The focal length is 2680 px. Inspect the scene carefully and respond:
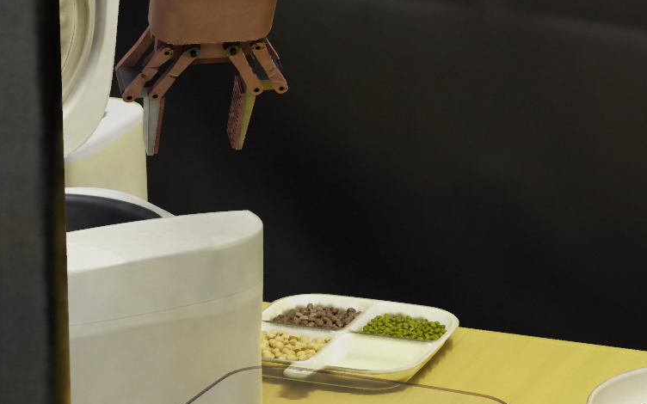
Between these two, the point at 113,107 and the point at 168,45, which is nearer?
the point at 168,45

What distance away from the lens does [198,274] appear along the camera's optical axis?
5.875 feet

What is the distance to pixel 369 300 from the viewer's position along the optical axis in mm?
2204

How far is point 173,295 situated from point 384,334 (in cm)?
39.5

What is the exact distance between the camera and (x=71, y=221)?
2.02m

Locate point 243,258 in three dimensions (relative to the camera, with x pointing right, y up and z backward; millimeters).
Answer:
(-55, -38, -1814)

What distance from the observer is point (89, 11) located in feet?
6.61

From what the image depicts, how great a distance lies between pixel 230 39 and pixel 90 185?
1.137ft

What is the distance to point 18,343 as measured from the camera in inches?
49.76

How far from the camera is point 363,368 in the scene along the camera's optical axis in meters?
2.10

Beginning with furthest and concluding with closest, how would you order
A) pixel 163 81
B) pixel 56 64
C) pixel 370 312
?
1. pixel 370 312
2. pixel 163 81
3. pixel 56 64

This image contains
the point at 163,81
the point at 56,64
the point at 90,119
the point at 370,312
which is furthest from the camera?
the point at 370,312

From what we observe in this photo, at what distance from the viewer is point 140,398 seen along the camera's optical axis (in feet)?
5.88

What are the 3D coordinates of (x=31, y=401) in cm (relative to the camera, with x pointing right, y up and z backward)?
(-13.9, -9.5, -127.3)

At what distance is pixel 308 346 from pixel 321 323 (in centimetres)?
5.1

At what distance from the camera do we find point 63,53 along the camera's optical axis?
2.03 metres

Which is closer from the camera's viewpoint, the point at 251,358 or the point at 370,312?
the point at 251,358

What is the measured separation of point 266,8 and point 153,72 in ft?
0.31

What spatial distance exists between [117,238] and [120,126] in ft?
1.38

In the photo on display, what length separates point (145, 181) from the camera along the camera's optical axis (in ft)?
7.44

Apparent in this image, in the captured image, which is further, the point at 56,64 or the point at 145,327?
the point at 145,327

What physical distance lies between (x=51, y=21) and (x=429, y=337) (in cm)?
95.4

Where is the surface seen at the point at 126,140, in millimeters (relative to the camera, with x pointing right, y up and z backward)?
(-164, 51, -2221)
